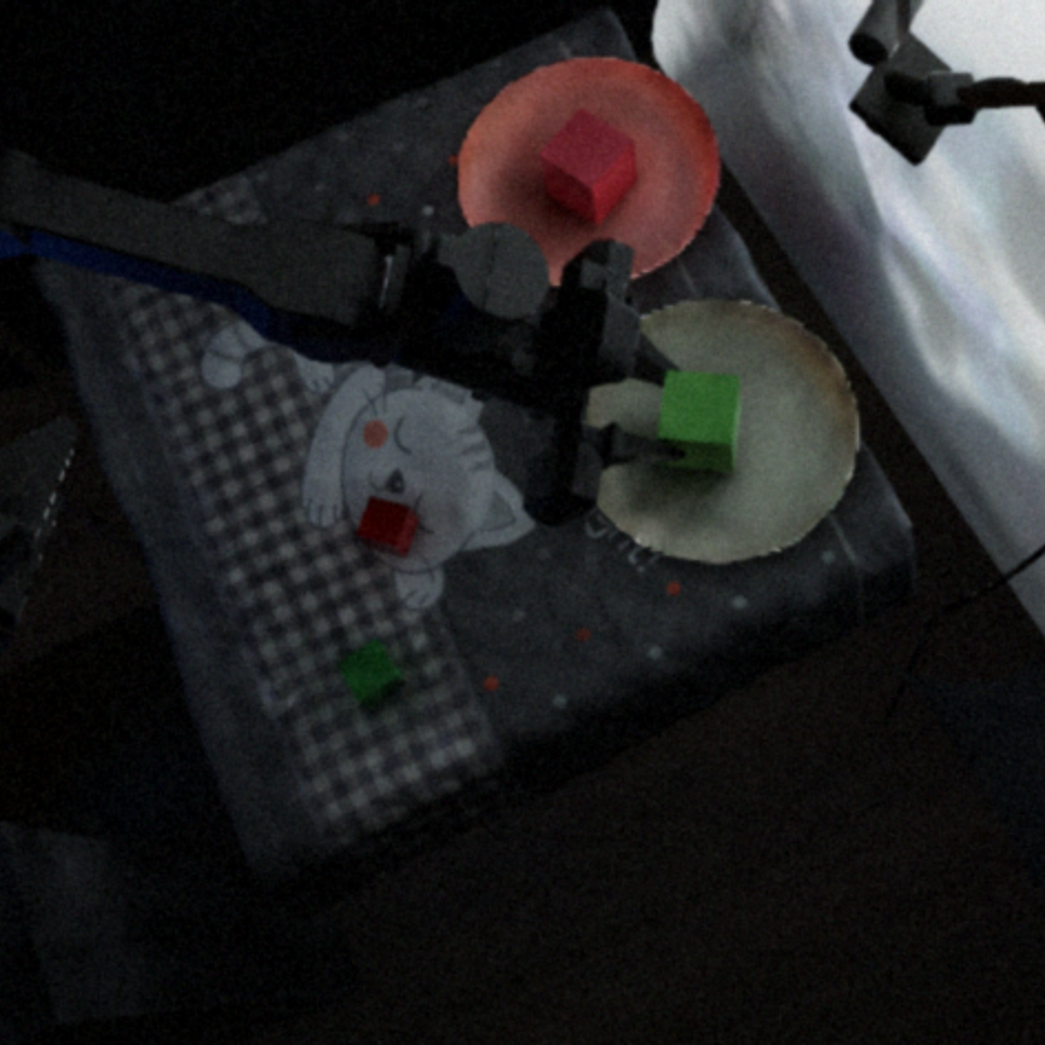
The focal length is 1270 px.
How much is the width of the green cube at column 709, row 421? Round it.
roughly 0.05 meters
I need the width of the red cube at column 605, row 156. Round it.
Close to 0.07 meters.
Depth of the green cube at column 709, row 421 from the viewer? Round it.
0.84 meters or so.
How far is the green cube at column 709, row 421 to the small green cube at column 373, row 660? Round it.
It's about 0.27 meters.
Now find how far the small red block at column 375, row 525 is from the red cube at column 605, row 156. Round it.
Somewhere around 0.31 meters.
